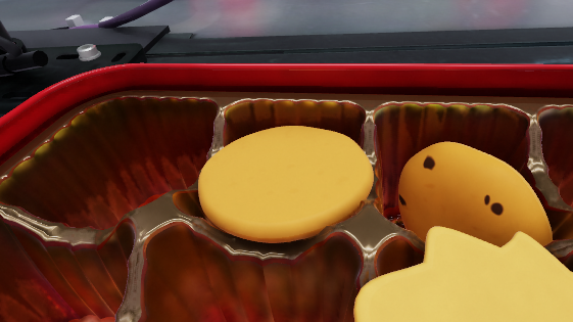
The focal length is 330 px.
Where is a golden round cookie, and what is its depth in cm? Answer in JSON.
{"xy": [273, 183], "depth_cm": 7.6}
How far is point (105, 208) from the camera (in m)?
0.105
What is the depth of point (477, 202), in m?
0.078
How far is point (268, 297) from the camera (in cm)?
7.4
